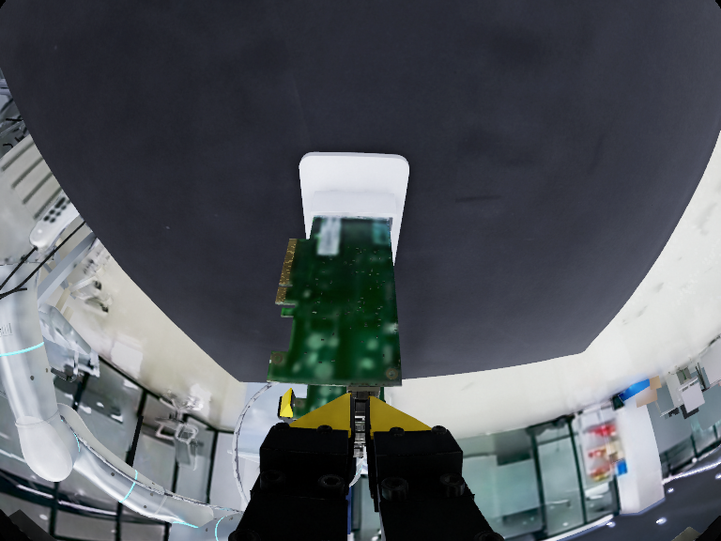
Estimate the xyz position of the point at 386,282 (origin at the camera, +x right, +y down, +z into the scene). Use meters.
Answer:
(0.015, 0.007, 0.174)

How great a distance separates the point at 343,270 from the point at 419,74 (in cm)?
13.2

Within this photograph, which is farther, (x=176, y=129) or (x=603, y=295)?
(x=603, y=295)

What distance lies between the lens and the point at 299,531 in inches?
1.55

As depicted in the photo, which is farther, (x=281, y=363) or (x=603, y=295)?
(x=603, y=295)

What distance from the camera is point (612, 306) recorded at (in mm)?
363

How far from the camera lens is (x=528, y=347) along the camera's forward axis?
443 mm

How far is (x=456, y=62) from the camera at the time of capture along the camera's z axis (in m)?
0.155

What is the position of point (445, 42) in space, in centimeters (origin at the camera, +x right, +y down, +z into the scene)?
(5.1, -13.8, 14.5)

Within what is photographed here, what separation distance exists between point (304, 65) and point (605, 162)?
0.823ft

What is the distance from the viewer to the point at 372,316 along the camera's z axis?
159mm

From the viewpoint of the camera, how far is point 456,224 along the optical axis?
25.7 centimetres

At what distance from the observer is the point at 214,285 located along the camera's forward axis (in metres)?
0.323

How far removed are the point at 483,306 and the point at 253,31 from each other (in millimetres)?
356

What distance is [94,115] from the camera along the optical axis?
0.161m

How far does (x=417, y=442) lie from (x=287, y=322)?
13.03 inches

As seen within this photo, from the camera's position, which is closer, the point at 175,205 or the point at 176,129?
the point at 176,129

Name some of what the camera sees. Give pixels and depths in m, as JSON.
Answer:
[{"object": "green network port card", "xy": [347, 267], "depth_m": 0.181}]
